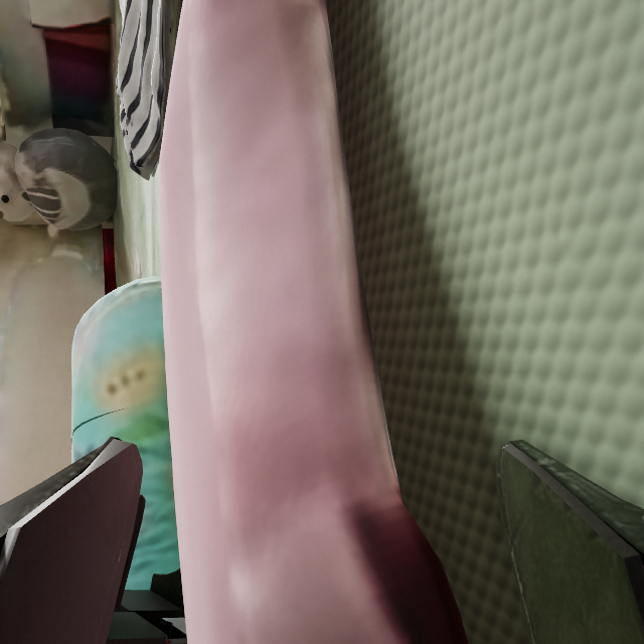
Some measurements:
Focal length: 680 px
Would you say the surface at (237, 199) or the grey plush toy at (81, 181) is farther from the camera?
grey plush toy at (81, 181)
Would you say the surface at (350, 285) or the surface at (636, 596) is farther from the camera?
surface at (350, 285)
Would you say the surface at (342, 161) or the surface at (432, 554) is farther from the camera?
surface at (342, 161)
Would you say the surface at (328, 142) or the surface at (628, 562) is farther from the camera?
surface at (328, 142)
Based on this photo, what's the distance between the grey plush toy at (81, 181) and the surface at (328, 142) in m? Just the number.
1.431
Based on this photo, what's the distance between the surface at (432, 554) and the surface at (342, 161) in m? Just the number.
0.102
